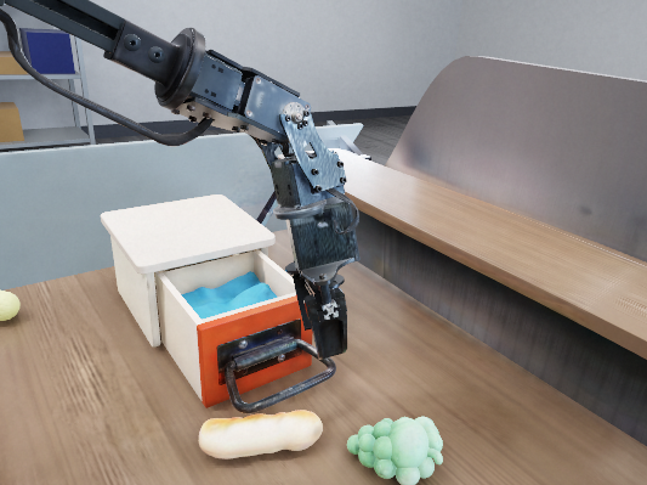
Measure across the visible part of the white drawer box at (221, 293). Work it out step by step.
Physical span ≈ 16.2 cm
Opposite edges: (142, 331), (279, 266)
Span in the image = sqrt((279 - 142)^2 + (331 - 266)^2) = 152 px
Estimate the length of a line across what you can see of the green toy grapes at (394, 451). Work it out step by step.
Physical span ≈ 7.5 cm
Opposite edges: (349, 451), (440, 451)
Span in the image = 440 - 349 = 91 px
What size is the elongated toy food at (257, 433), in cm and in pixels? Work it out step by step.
Physical span ≈ 10.0 cm
Opposite edges: (199, 440), (322, 427)
Span in the image = sqrt((322 - 199)^2 + (440 - 427)^2) = 124 px
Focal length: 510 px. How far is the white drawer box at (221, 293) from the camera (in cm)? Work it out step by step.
Depth = focal length * physical span / span in the image = 510 * 16.2 / 152 = 54.4 cm
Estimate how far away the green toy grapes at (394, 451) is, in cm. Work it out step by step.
Depth = focal length * physical span / span in the image = 510 * 7.5 / 91 = 42.0 cm
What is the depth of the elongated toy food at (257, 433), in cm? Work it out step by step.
Depth = focal length * physical span / span in the image = 510 * 10.0 / 124 = 41.1 cm
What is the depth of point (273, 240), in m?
0.58
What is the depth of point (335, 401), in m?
0.49
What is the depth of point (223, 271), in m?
0.56
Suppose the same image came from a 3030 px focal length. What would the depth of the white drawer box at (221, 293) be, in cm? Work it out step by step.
Depth = focal length * physical span / span in the image = 3030 * 16.2 / 152 = 322.9 cm
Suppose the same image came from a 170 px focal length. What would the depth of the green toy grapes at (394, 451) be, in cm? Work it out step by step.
Depth = focal length * physical span / span in the image = 170 * 7.5 / 91 = 14.0 cm
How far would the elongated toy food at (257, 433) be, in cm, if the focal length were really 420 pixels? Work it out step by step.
Depth = focal length * physical span / span in the image = 420 * 10.0 / 124 = 33.9 cm
